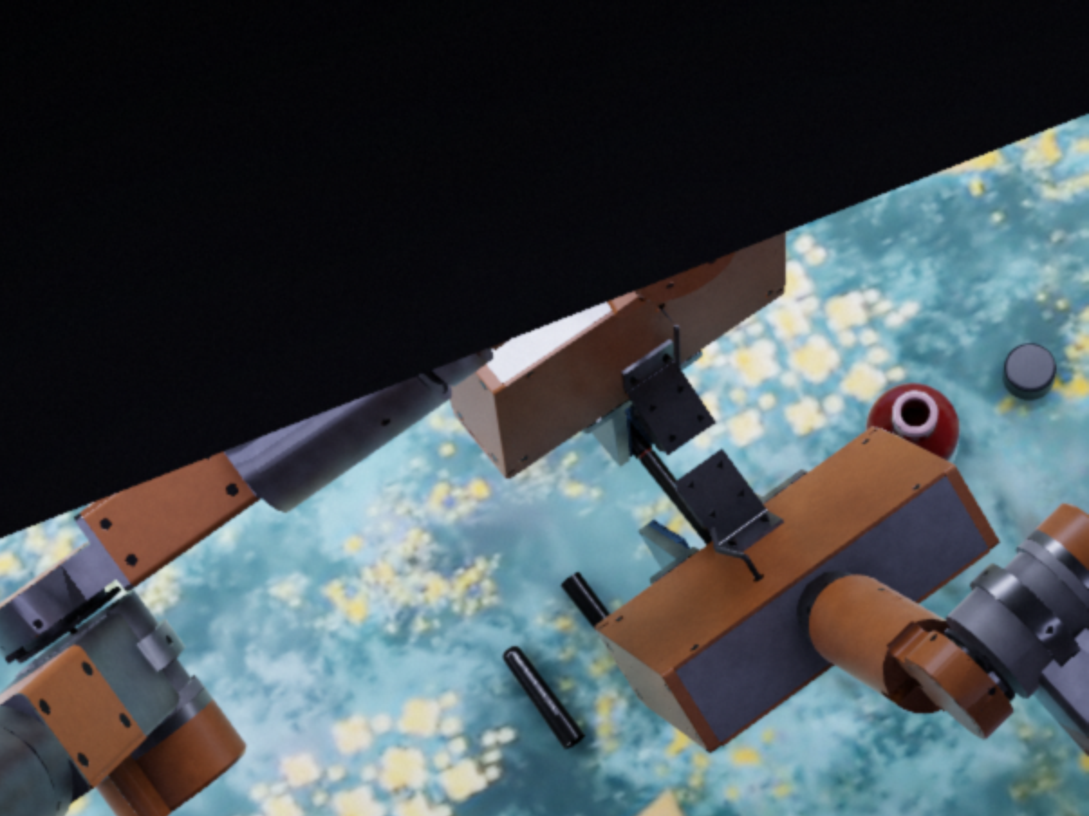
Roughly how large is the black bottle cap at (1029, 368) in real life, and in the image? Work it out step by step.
Physical size: about 2.8 cm
Edge pixels: (1029, 343), (1029, 400)
Size in the image = 400 - 343 = 57 px
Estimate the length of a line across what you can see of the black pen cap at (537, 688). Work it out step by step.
Physical size: about 5.6 cm
Edge pixels: (509, 648), (575, 743)
Size in the image = sqrt((575 - 509)^2 + (743 - 648)^2) = 116 px
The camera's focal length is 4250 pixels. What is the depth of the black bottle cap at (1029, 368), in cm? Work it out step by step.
Depth = focal length * physical size / size in the image = 4250 * 2.8 / 57 = 208.8 cm
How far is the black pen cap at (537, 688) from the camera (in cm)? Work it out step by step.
Depth = focal length * physical size / size in the image = 4250 * 5.6 / 116 = 205.2 cm
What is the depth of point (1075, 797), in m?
2.016
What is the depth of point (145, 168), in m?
1.264
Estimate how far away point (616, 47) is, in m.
1.313
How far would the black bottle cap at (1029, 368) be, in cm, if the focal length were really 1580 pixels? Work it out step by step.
Depth = focal length * physical size / size in the image = 1580 * 2.8 / 57 = 77.6 cm
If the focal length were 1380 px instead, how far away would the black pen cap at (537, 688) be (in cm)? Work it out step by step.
Depth = focal length * physical size / size in the image = 1380 * 5.6 / 116 = 66.6 cm
